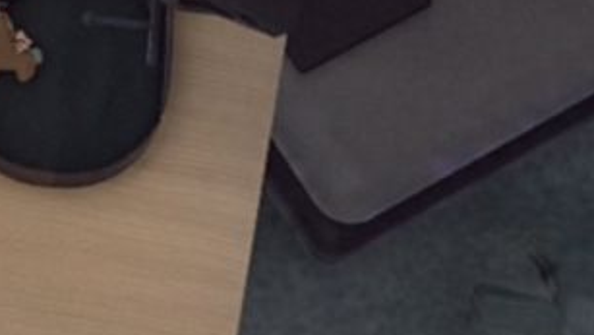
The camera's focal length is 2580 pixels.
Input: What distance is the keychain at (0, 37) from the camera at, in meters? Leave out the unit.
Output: 1.84
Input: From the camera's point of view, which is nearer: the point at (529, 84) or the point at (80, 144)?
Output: point at (80, 144)
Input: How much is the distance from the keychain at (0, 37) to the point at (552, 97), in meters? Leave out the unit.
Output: 0.75
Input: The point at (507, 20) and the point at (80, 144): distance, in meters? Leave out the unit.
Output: 0.72
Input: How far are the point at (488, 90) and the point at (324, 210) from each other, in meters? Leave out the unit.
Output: 0.19
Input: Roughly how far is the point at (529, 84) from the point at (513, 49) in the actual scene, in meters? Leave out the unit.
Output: 0.04
